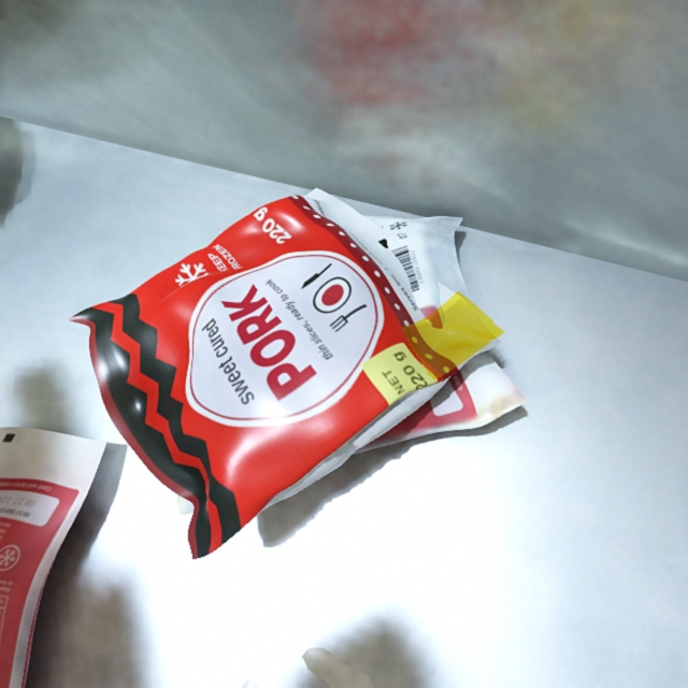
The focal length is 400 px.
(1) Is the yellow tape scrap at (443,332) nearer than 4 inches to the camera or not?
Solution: No
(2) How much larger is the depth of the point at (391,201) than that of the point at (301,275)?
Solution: 2.4 inches
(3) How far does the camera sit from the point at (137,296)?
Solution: 7.5 inches
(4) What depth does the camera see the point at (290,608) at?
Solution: 7.0 inches
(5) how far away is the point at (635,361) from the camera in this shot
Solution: 7.7 inches
